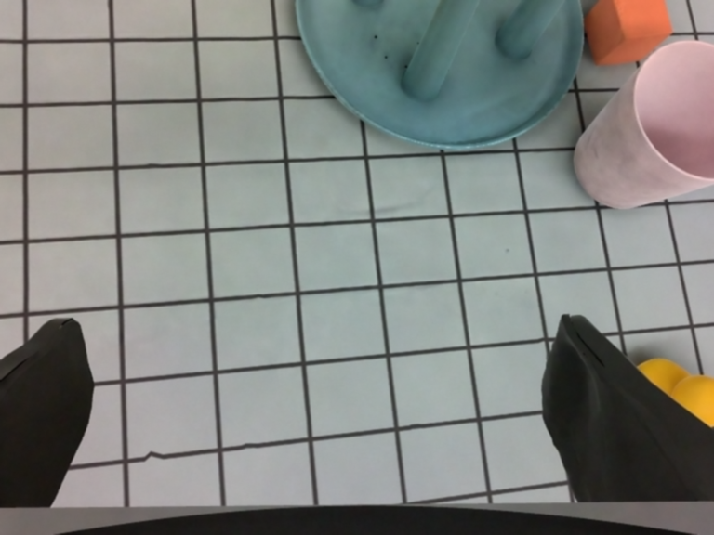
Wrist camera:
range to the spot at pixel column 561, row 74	16 inches
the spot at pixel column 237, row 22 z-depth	15 inches
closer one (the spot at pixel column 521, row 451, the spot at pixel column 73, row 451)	the spot at pixel column 73, row 451
